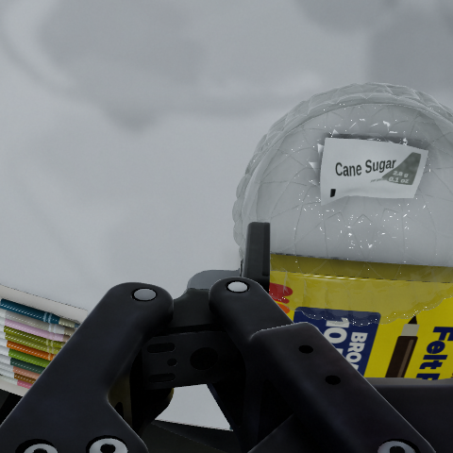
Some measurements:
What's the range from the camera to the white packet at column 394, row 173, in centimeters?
Roughly 29.3 centimeters.

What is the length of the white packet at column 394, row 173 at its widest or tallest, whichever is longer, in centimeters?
Maybe 5.3 centimeters.

